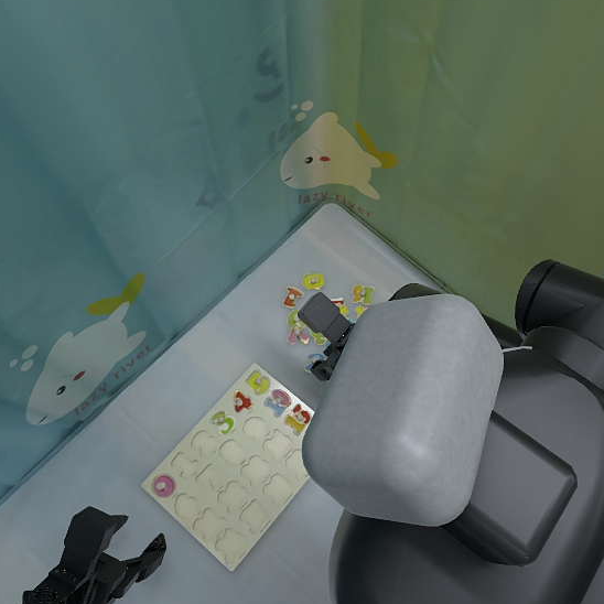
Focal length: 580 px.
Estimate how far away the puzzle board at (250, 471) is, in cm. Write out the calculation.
Physical size: about 21.7 cm
Endpoints: (198, 423), (286, 504)
Apparent size = sqrt((286 - 198)^2 + (504 - 423)^2) = 120 px
Depth = focal length * physical size / apparent size = 580 * 21.7 / 120 = 104.9 cm
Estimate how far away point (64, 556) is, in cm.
72.3
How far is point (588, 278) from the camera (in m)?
0.58
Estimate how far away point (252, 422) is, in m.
1.07
